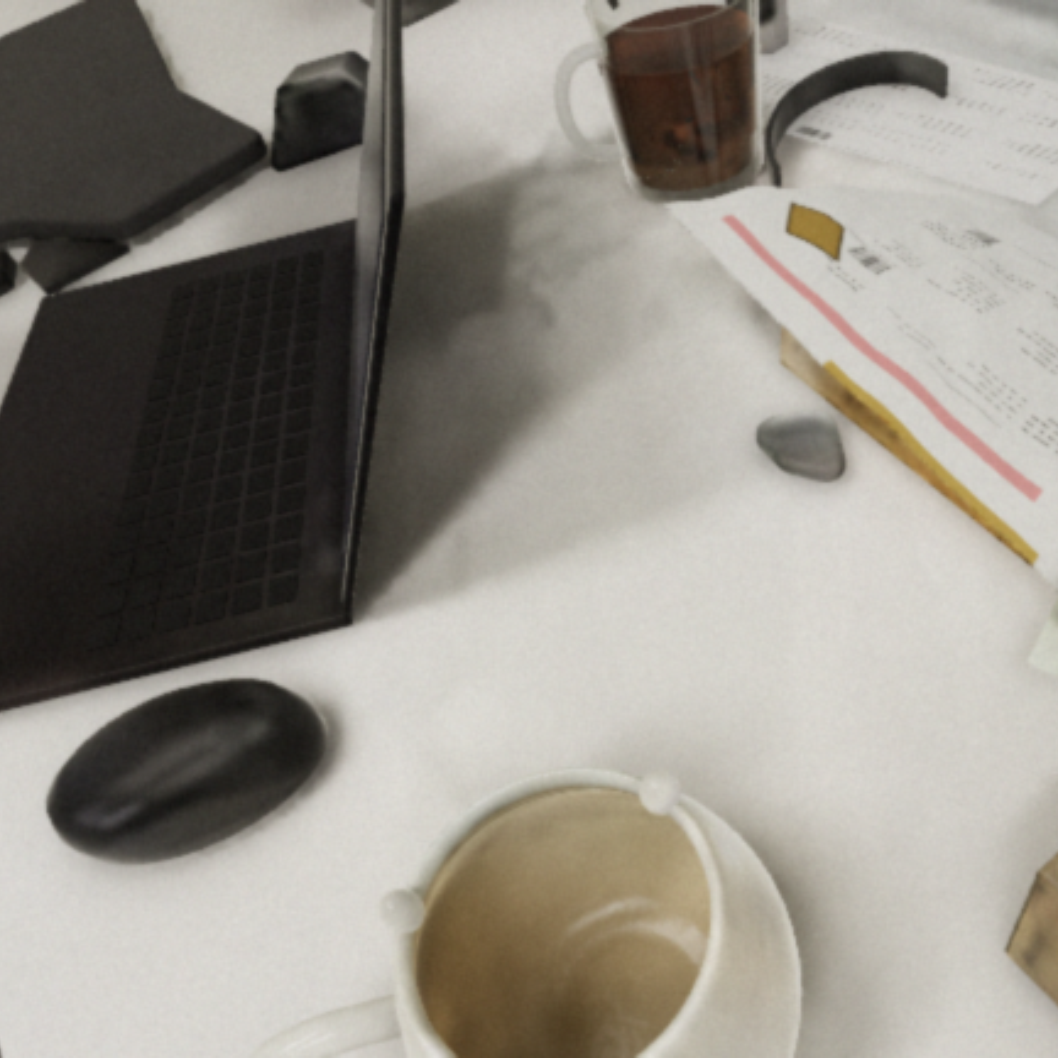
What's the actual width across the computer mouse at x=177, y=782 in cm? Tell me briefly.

Looks like 6.4 cm.

